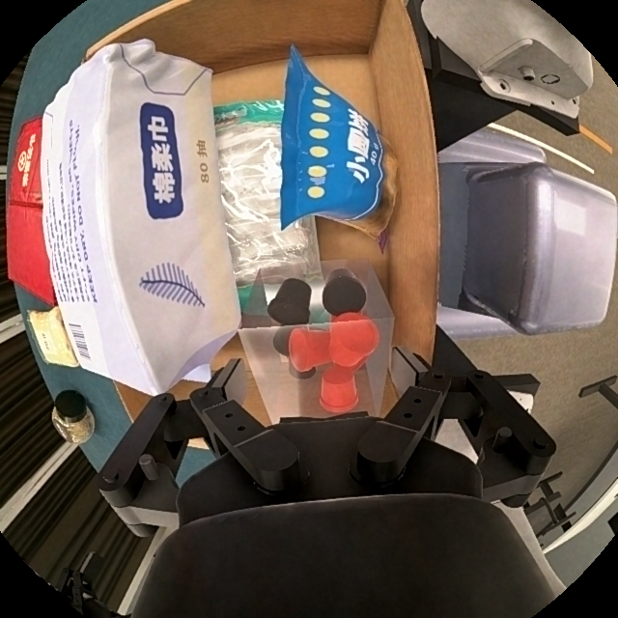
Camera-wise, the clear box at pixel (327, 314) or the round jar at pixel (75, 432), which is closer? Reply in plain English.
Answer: the clear box
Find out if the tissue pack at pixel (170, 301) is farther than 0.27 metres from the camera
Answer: nope
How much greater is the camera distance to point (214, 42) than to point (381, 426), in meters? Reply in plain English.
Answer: Estimated 0.068 metres.
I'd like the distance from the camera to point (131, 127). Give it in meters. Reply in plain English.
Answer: It's 0.089 metres away.
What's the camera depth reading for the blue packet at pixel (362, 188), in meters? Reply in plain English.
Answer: Somewhere near 0.141 metres.
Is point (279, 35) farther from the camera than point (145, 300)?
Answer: yep
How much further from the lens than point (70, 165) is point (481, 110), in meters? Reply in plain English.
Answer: 0.139 metres more distance.
